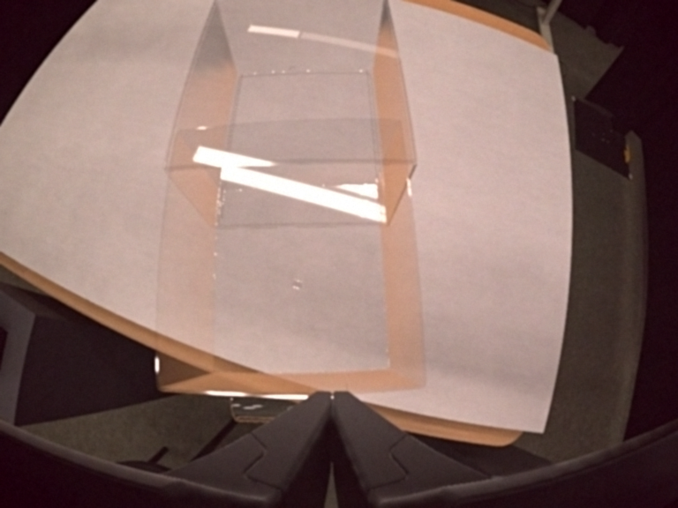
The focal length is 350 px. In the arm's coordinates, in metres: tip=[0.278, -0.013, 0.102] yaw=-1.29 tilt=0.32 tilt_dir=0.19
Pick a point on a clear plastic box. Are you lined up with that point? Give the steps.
Clear plastic box: at (260, 154)
Spot straight below the gripper: (329, 370)
Gap right in the picture ~ -0.043 m
Gap up in the picture ~ 0.126 m
Picture right, in the arm's axes = (cos(yaw), sin(yaw)) = (cos(-1.29), sin(-1.29)) = (0.277, -0.961)
Picture up, in the arm's axes = (-sin(yaw), cos(yaw)) = (0.961, 0.277)
Move = gap right * picture right + gap up * picture up = -0.043 * (0.277, -0.961) + 0.126 * (0.961, 0.277) = (0.109, 0.076) m
Goal = tip + move = (0.278, -0.013) + (0.109, 0.076) = (0.387, 0.063) m
Distance to move = sqrt(0.109**2 + 0.076**2) = 0.133 m
Lined up (within 0.02 m)? 0.133 >= 0.02, so no
